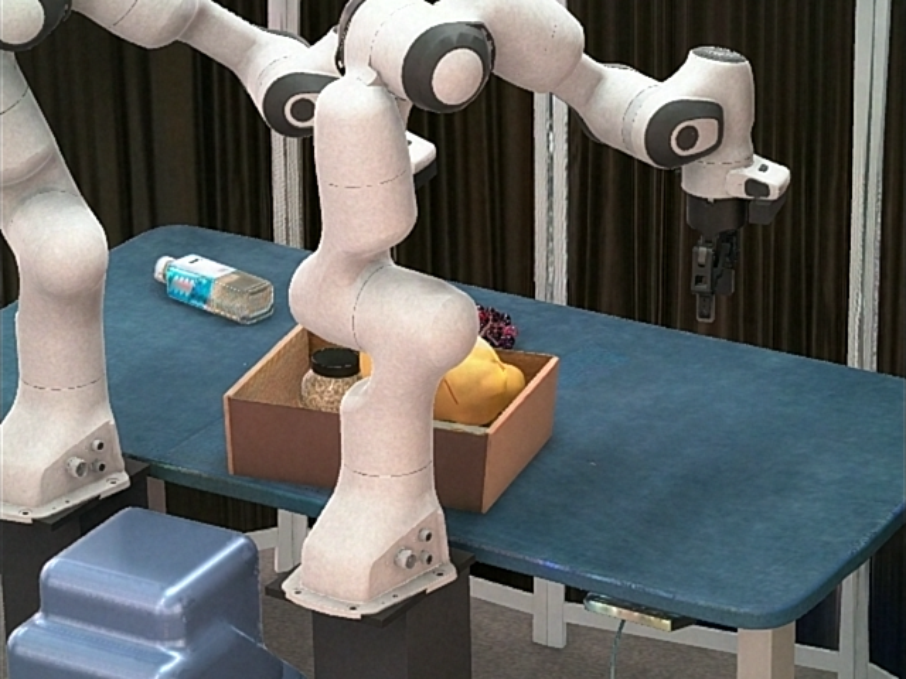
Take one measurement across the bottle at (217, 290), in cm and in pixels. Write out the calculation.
Physical size ≈ 7.2 cm
Endpoints: (210, 311), (227, 266)
Size in pixels = √((227 − 210)² + (311 − 266)²) = 48 px
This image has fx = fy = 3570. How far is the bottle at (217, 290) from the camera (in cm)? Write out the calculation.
Distance from the camera = focal length × physical size / size in pixels = 3570 × 7.2 / 48 = 535.5 cm
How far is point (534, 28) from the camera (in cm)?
412.0
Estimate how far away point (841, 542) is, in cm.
438.9
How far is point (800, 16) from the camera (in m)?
5.128
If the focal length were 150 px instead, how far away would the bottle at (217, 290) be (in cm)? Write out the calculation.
Distance from the camera = focal length × physical size / size in pixels = 150 × 7.2 / 48 = 22.5 cm
